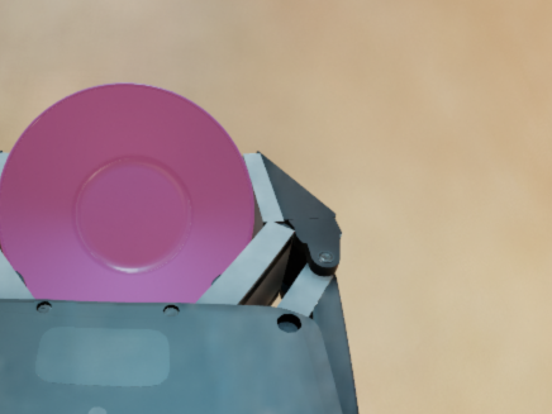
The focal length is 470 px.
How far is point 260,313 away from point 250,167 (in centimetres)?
7.2

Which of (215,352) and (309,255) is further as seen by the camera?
(309,255)

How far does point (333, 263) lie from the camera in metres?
0.124

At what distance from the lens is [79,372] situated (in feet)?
0.236

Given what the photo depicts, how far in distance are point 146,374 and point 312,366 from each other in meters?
0.029

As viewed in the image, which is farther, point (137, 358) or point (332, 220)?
point (332, 220)

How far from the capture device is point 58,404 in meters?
0.066

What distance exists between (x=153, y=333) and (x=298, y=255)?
0.063 m

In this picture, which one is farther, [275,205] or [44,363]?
[275,205]

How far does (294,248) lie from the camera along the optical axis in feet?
0.450

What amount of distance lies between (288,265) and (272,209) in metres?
0.018

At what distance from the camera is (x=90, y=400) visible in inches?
2.69

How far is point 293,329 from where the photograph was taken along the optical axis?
9.1 centimetres

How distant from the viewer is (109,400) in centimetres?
6.9

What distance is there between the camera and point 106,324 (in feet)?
0.266

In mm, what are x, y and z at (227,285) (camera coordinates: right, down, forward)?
(-11, 19, 112)

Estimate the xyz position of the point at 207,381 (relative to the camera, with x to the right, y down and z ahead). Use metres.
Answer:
(-0.010, 0.030, 0.076)

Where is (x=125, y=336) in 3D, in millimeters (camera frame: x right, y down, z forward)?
(-26, 24, 80)

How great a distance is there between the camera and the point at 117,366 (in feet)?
0.245

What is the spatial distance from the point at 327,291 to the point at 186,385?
55 millimetres

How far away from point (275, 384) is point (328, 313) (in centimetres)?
4.1
